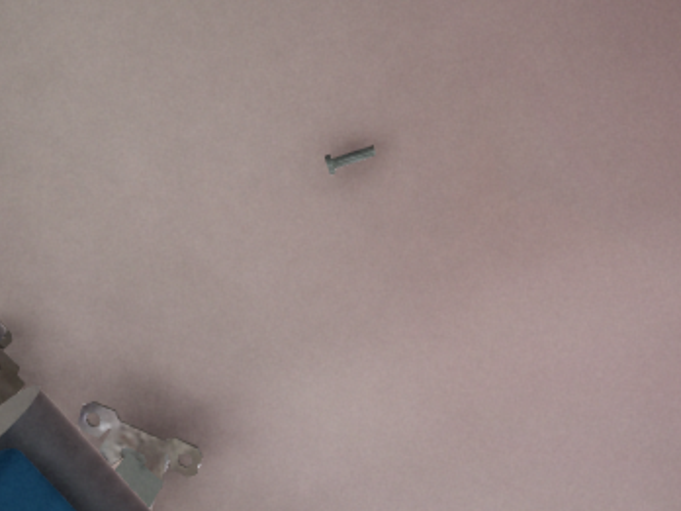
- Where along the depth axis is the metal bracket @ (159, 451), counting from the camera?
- 236 millimeters
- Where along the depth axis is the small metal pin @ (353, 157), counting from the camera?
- 230 millimeters
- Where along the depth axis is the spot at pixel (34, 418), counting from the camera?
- 92 millimeters
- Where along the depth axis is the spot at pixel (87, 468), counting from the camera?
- 94 millimeters
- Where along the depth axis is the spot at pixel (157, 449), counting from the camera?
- 236 millimeters
